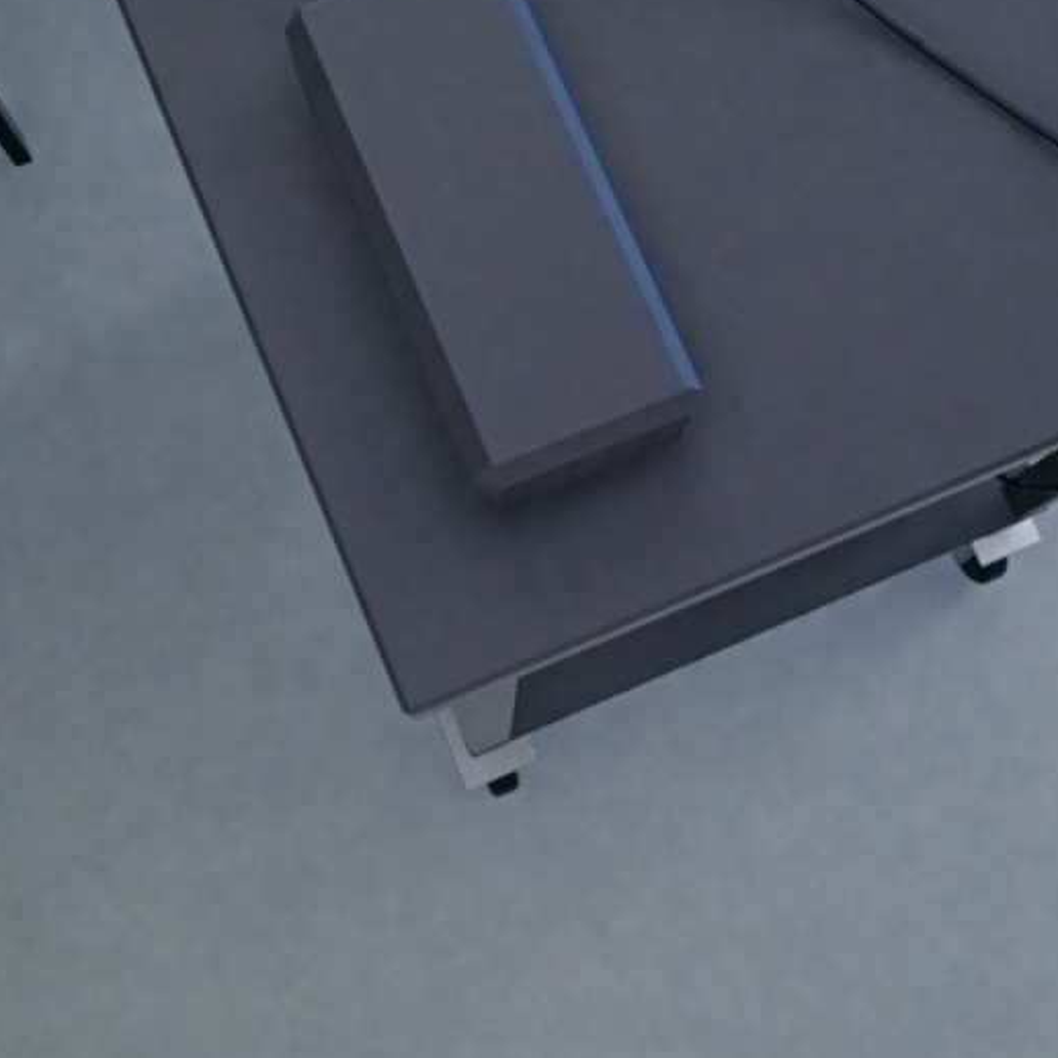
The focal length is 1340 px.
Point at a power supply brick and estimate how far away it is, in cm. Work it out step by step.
Pixel: (423, 60)
Opposite edges: (377, 270), (604, 174)
Span in the image = √((604 − 377)² + (270 − 174)²) = 246 px
Actual span ≈ 6.3 cm
Depth = focal length × actual span ÷ span in the image = 1340 × 6.3 ÷ 246 = 34.3 cm
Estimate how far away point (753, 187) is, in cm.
38.7
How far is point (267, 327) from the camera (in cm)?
36.3
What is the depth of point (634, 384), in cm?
33.4
